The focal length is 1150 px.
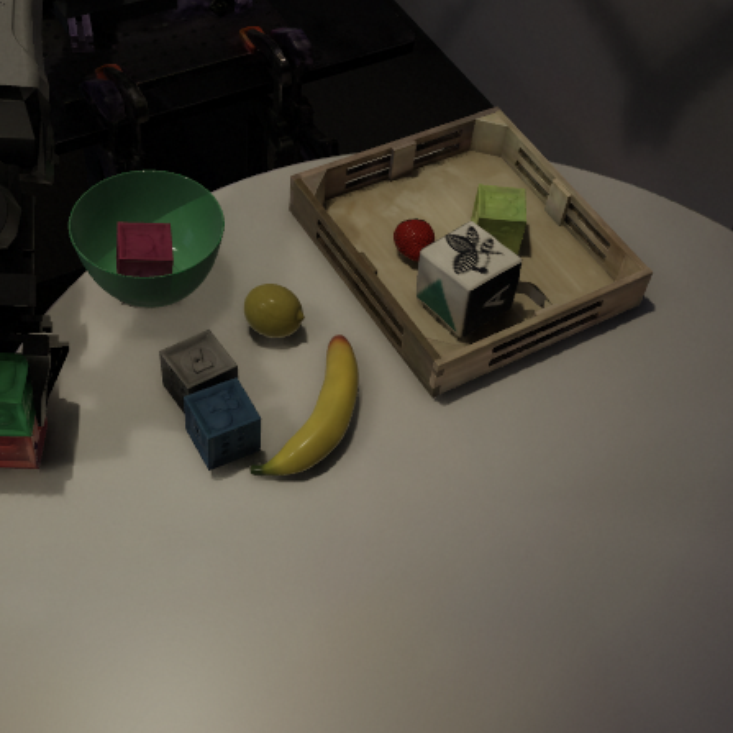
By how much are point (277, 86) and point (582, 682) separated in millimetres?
786

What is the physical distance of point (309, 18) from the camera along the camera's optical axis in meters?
1.489

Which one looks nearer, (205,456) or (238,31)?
(205,456)

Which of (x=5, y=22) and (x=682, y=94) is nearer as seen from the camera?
(x=5, y=22)

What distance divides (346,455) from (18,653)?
0.346 meters

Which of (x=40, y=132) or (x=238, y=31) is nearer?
(x=40, y=132)

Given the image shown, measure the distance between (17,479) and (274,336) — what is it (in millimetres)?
286

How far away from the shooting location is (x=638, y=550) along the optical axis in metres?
1.082

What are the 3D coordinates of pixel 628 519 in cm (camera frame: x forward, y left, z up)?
(110.3, -25.4, -14.8)

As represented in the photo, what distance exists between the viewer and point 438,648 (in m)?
1.003

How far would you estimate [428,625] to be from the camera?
1016 millimetres

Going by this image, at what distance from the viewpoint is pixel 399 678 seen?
98.4 cm

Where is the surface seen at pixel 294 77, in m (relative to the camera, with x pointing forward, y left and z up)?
(1.410, 0.086, 0.346)

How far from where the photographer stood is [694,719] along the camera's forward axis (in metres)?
0.981

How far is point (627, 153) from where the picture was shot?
7.412ft

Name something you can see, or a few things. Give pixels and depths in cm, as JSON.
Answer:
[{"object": "green bowl", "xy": [184, 197], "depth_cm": 123.3}, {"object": "lemon", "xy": [266, 314], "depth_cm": 116.7}, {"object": "toy banana", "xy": [330, 432], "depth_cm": 109.6}, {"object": "green block", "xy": [5, 382], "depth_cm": 101.2}]

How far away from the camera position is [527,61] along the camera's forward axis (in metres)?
2.438

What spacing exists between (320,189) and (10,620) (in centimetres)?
56.7
